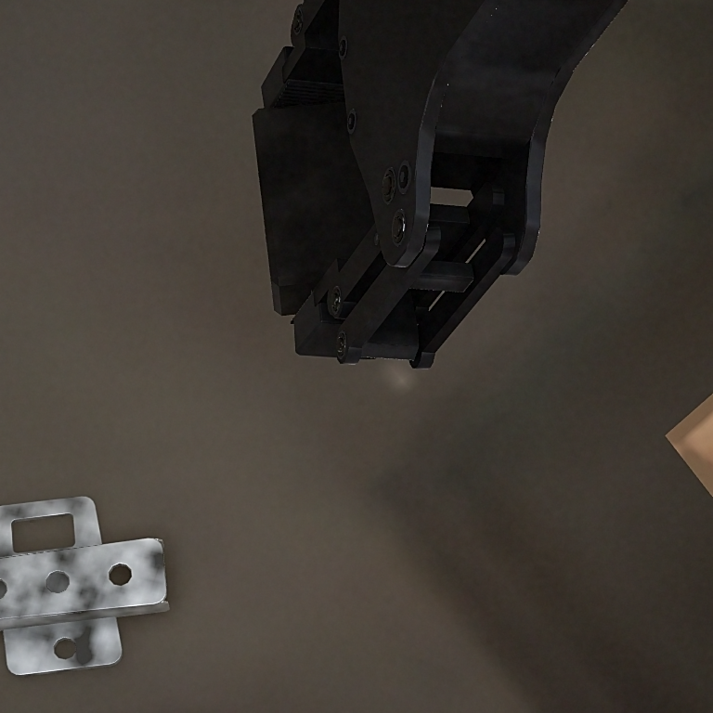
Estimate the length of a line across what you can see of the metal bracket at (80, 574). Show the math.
True size ≈ 4.1 cm
Edges: (72, 496), (91, 668)
Apparent size = √((91 − 72)² + (668 − 496)²) = 173 px
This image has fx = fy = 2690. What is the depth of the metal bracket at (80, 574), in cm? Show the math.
Distance from the camera = focal length × true size / apparent size = 2690 × 4.1 / 173 = 63.8 cm
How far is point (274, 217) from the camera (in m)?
0.56
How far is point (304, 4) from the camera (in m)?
0.55
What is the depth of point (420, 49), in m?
0.48
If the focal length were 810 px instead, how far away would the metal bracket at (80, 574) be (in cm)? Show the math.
Distance from the camera = focal length × true size / apparent size = 810 × 4.1 / 173 = 19.2 cm
